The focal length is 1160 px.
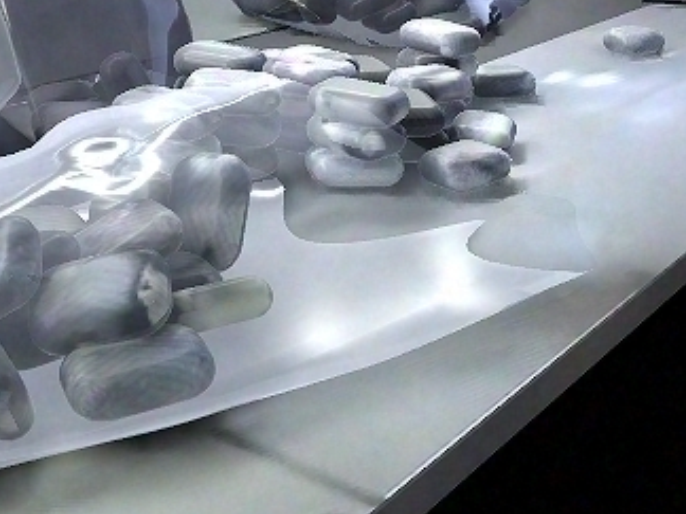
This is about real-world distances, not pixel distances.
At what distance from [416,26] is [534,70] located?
0.188m

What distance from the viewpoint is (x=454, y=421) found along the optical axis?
0.491m

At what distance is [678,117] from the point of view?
95.0cm

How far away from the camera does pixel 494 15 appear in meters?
1.192

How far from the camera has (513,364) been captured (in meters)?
0.542

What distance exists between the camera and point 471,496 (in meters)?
1.728

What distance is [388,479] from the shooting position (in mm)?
449

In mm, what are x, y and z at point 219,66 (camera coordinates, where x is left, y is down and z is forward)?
(83, -128, 787)

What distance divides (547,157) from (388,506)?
445 mm

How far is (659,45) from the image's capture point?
1147 millimetres

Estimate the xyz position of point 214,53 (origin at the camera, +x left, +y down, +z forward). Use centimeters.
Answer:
(8.6, -13.7, 79.3)

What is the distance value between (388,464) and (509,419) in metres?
0.083

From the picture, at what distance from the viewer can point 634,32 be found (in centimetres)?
113.9

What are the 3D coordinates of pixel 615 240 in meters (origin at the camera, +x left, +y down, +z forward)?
(-0.163, -0.010, 0.694)

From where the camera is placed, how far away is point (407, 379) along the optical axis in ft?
1.713

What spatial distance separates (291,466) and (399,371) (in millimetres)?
94
